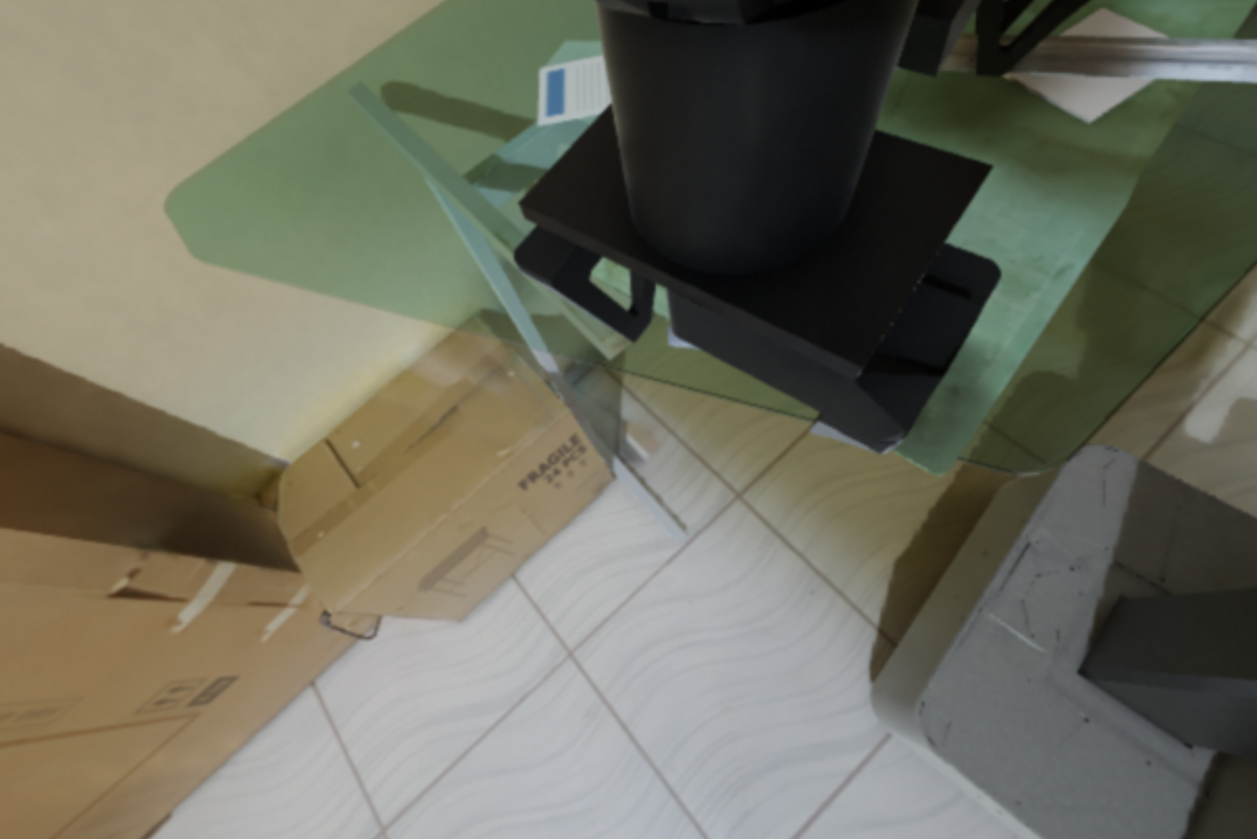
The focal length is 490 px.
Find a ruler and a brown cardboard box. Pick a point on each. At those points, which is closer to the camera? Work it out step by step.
Ruler: at (1072, 51), depth ≈ 27.6 cm
Brown cardboard box: at (519, 467), depth ≈ 73.5 cm
Depths: 27.6 < 73.5
Closer: ruler
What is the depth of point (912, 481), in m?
0.955
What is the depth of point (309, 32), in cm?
45.8
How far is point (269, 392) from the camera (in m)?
0.677
